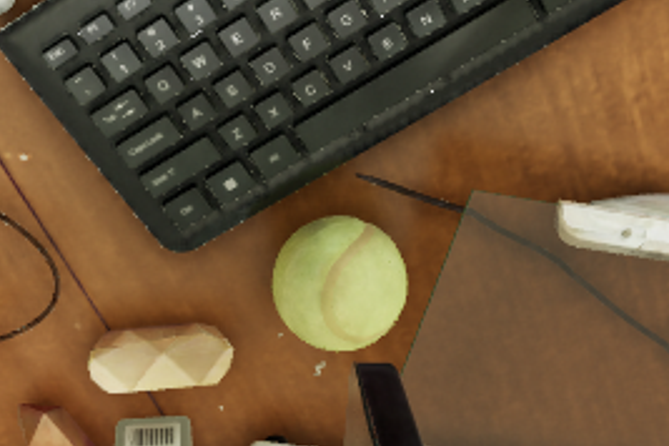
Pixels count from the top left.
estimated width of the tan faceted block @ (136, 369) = 3.2 centimetres.
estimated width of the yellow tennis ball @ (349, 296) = 6.0 centimetres.
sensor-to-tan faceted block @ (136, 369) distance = 51.9 centimetres.
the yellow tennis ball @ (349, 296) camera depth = 45.9 centimetres.
